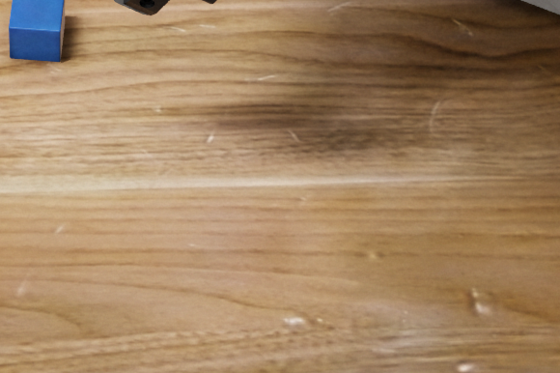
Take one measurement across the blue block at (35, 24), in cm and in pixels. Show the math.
Physical size: about 2.9 cm
Opposite edges: (9, 22), (64, 27)
Apparent size = sqrt((64 - 9)^2 + (27 - 22)^2) = 55 px
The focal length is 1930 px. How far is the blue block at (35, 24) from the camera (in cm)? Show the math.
Depth = focal length * physical size / apparent size = 1930 * 2.9 / 55 = 101.8 cm
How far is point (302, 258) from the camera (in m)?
0.894
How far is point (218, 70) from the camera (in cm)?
95.5
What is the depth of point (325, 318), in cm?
87.6
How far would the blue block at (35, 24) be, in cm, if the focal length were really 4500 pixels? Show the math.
Depth = focal length * physical size / apparent size = 4500 * 2.9 / 55 = 237.3 cm
